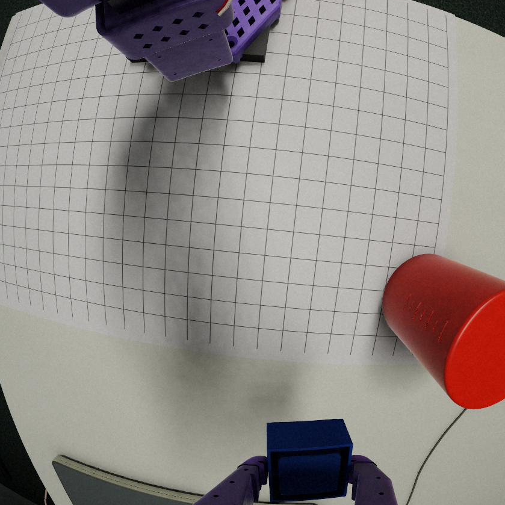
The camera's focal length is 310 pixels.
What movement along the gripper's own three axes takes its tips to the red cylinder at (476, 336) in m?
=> right 0.08, then up 0.05, then forward 0.01
